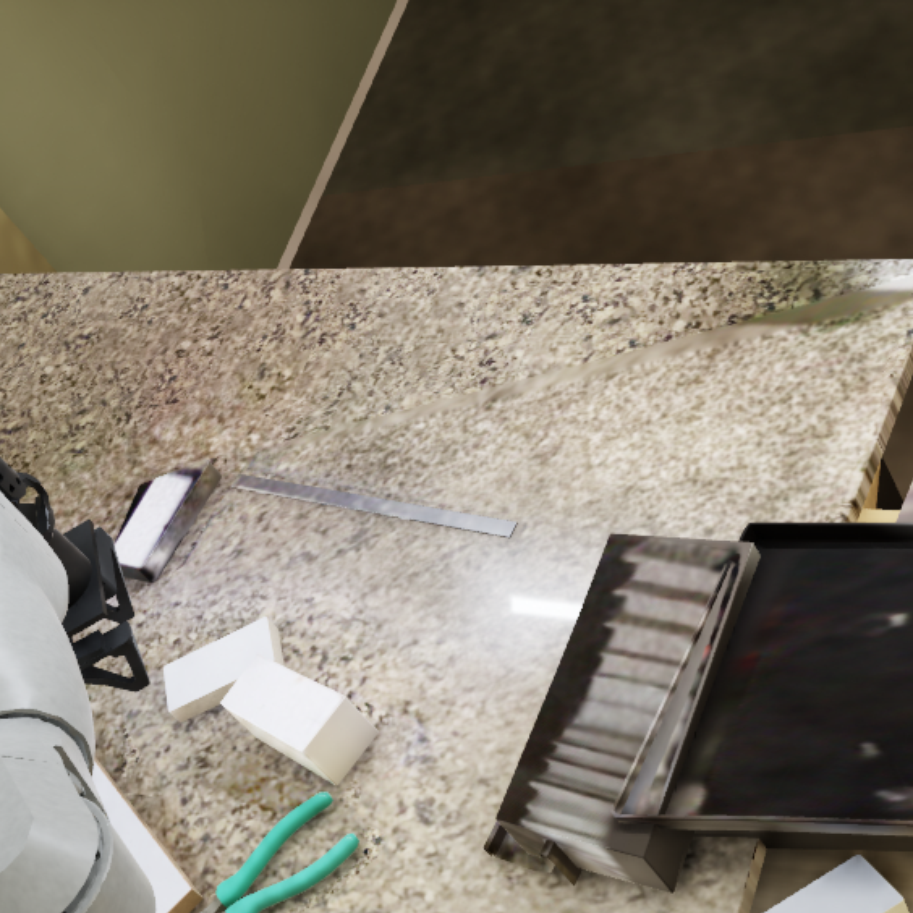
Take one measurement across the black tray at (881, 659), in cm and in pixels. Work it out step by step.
Real size ≈ 21.5 cm
Edges: (840, 849), (847, 523)
Size in the image = sqrt((847 - 840)^2 + (849 - 523)^2) = 326 px
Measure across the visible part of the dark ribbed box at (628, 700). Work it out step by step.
Real size ≈ 23.8 cm
Edges: (582, 868), (674, 537)
Size in the image = sqrt((674 - 582)^2 + (868 - 537)^2) = 344 px
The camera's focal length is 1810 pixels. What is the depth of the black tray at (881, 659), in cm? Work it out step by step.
Depth = focal length * real size / size in the image = 1810 * 21.5 / 326 = 119.4 cm
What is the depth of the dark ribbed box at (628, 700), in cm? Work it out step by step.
Depth = focal length * real size / size in the image = 1810 * 23.8 / 344 = 125.2 cm
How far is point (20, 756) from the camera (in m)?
0.971
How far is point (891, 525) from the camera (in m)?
1.187
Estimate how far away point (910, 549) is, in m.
1.188
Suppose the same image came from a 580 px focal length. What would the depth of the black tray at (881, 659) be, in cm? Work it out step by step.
Depth = focal length * real size / size in the image = 580 * 21.5 / 326 = 38.3 cm
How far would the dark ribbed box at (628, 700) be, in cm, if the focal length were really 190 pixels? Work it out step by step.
Depth = focal length * real size / size in the image = 190 * 23.8 / 344 = 13.1 cm
